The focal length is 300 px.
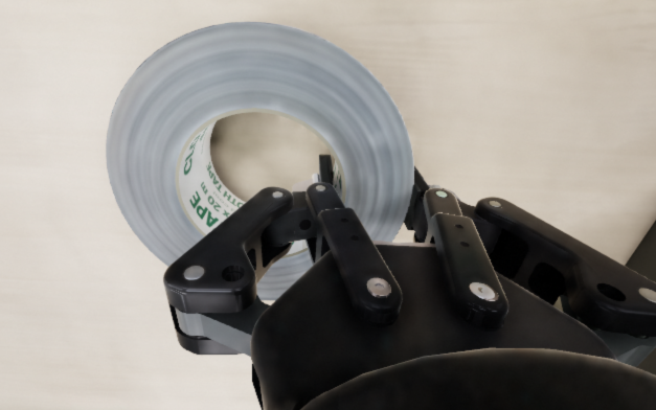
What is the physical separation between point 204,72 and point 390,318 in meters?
0.104

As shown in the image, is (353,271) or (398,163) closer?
(353,271)

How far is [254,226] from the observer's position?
99 mm

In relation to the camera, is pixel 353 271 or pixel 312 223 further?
pixel 312 223

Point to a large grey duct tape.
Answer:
(170, 111)

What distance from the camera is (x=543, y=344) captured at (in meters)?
0.074

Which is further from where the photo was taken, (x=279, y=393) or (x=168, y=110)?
(x=168, y=110)

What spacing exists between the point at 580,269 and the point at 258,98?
0.117 metres

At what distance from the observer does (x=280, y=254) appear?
4.86 inches

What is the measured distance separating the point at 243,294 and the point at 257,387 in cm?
2.1

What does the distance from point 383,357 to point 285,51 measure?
100 millimetres

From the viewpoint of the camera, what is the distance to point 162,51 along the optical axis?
10.4 centimetres

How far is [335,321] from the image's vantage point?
7.3cm

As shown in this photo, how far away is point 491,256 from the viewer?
5.17 inches

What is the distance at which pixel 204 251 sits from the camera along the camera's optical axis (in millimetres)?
85

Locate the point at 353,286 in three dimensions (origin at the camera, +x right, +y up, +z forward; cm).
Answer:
(0.6, -2.0, 7.6)

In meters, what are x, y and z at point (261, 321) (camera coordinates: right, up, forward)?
(-0.016, -0.027, 0.072)

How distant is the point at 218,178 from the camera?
180mm
